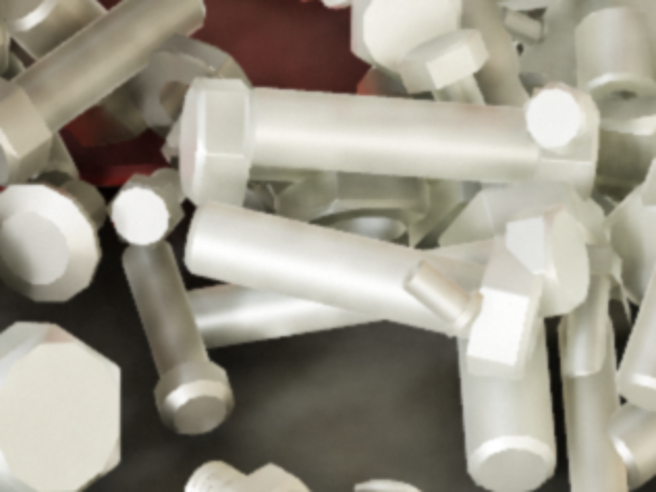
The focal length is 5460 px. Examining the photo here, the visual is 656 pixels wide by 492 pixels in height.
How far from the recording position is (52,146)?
20.31 inches

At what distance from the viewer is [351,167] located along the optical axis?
0.504 meters

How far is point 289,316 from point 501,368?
23 mm

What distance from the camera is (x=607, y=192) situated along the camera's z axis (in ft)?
1.694

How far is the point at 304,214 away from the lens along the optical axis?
0.509 m

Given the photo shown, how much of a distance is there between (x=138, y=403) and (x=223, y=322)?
1.1 cm

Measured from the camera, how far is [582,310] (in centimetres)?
50.1

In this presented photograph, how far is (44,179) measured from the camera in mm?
514

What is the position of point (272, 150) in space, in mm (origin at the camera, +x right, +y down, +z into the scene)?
(-5, -9, 502)

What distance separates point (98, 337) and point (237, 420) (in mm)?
17

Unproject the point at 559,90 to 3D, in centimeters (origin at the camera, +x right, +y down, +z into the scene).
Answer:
(2.1, -1.4, 49.9)

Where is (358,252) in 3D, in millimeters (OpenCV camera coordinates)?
(3, 1, 494)

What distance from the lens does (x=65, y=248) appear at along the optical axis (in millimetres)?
506

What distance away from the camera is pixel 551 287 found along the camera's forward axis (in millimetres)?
491

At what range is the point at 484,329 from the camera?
490 mm
